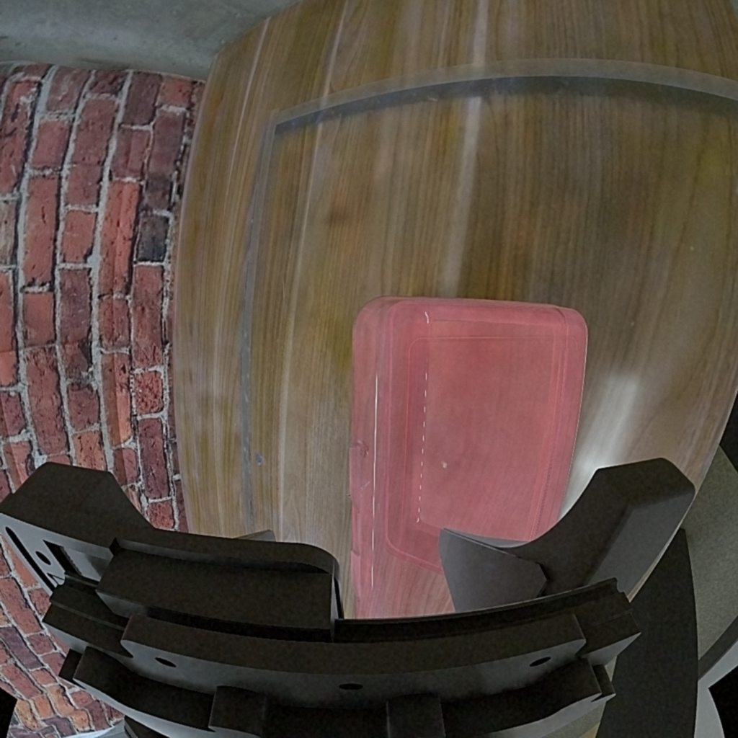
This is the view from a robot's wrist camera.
Which is the more distant of point (363, 140) and point (457, 138)? point (363, 140)
Point (204, 318) further away than point (135, 648)? yes
Give me the depth of point (648, 134). 152 mm
